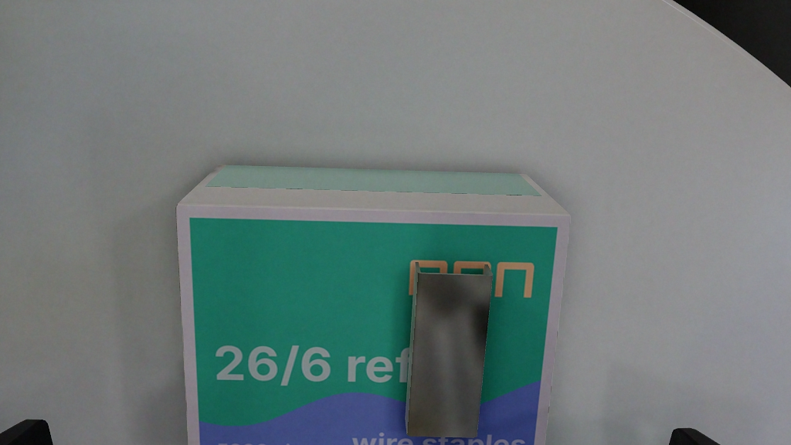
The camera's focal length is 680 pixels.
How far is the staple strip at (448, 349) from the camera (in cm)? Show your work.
Actual span ≈ 1.3 cm
Opposite edges: (409, 347), (484, 352)
Span in pixels = √((484 − 409)² + (352 − 347)²) = 75 px
Depth = focal length × actual span / span in pixels = 680 × 1.3 / 75 = 11.8 cm
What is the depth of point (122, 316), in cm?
15.1
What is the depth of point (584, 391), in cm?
16.1
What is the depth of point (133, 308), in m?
0.15
